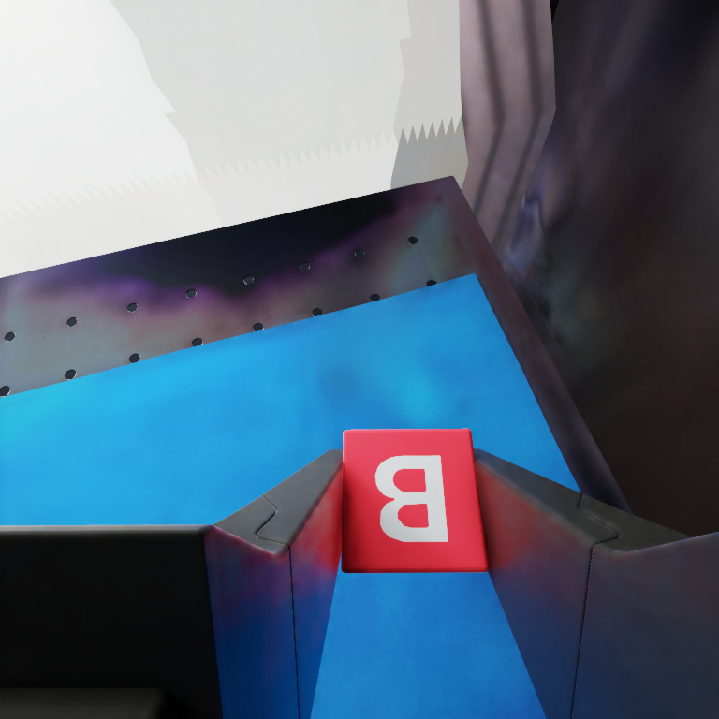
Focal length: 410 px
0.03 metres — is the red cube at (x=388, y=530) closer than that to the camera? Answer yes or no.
No
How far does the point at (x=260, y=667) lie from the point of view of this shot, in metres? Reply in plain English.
From the viewpoint of this photo, the point at (x=260, y=667) is 0.045 metres away.
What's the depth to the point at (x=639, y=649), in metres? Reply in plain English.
The point at (x=639, y=649) has a depth from the camera of 0.046 metres.
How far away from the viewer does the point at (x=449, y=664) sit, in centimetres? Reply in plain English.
In camera coordinates, the point at (x=449, y=664) has a depth of 14.0 centimetres.
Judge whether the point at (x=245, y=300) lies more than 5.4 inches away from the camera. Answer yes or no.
Yes
